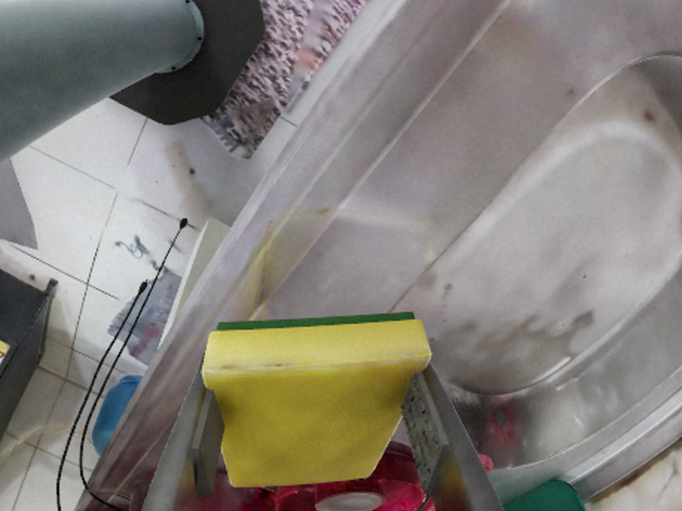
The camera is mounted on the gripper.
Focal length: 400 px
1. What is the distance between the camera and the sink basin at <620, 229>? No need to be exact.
31 cm
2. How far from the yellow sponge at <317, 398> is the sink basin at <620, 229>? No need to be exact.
33 cm
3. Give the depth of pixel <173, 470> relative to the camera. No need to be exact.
8 cm
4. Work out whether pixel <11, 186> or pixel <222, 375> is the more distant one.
pixel <11, 186>
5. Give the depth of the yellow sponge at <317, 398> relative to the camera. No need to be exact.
13 cm
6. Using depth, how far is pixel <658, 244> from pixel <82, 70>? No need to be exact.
64 cm
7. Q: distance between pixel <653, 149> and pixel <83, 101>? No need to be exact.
60 cm
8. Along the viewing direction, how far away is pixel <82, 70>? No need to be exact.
35 cm
